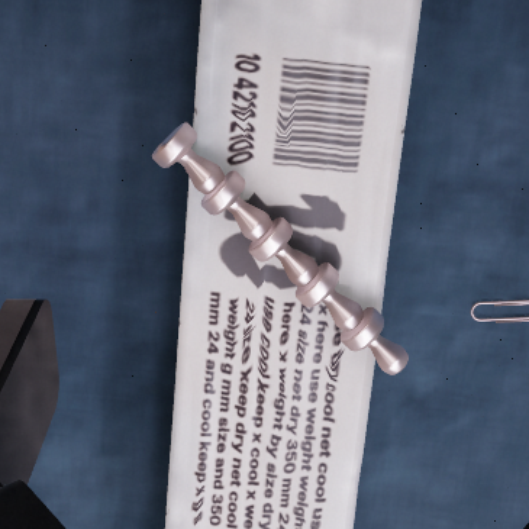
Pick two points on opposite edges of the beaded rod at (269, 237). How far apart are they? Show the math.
Actual size: about 7.9 cm
Edges: (166, 138), (403, 367)
Size in the image = sqrt((403 - 166)^2 + (367 - 138)^2) = 330 px
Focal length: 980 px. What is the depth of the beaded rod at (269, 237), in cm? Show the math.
Depth = focal length * actual size / size in the image = 980 * 7.9 / 330 = 23.5 cm
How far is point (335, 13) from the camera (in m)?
0.219
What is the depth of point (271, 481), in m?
0.252
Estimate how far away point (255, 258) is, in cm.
23.0
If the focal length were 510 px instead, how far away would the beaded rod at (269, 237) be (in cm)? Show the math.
Depth = focal length * actual size / size in the image = 510 * 7.9 / 330 = 12.2 cm
